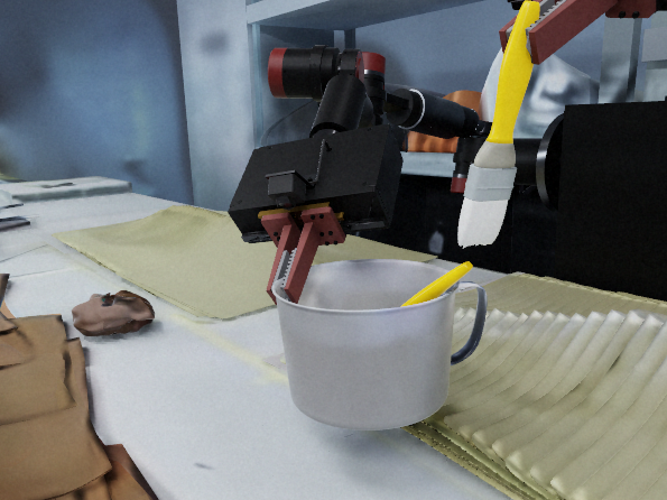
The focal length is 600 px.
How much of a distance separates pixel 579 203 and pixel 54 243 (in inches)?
44.96

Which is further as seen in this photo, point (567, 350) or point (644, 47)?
point (644, 47)

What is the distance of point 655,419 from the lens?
476mm

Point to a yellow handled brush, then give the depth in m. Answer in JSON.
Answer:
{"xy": [463, 269], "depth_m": 0.399}

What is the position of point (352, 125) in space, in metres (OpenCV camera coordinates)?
(0.018, -0.121, 0.581)

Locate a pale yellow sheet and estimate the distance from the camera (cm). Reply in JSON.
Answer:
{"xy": [109, 250], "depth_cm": 122.4}

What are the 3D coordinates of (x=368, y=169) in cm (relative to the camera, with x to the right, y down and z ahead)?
(2.9, -6.6, 49.5)

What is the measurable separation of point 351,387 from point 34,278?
88.3cm

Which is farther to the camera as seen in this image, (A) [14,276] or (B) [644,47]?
(B) [644,47]

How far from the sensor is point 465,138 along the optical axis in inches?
44.46

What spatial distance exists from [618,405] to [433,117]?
0.617 metres

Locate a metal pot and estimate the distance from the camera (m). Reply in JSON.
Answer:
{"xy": [387, 355], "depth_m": 0.394}

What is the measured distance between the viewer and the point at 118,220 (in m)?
1.715

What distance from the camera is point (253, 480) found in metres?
0.452

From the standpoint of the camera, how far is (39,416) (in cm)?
53.5

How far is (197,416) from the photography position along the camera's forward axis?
1.814 feet

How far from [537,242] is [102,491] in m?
1.987

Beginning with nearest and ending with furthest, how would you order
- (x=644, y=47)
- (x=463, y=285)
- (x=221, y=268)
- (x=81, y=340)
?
1. (x=463, y=285)
2. (x=81, y=340)
3. (x=221, y=268)
4. (x=644, y=47)

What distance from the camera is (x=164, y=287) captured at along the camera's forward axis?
0.957m

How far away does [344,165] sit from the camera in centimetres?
51.1
